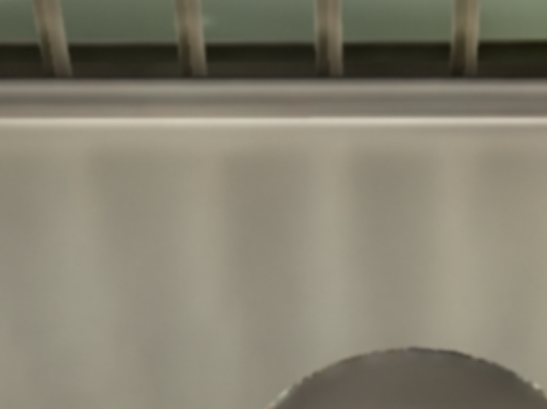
Question: How much distance separates the camera from the surface at (206,4) (metres)?
Answer: ~0.555 m

Question: Say the depth of the surface at (307,113). (Unit: metres)
Answer: ~0.488 m

Question: Please give distance of the surface at (311,311) from the surface at (365,22). (Unit: metres)
Answer: ~0.174 m

Question: How much distance lies between the surface at (30,353) and the surface at (307,113), point to point (metres)?
Answer: ~0.147 m

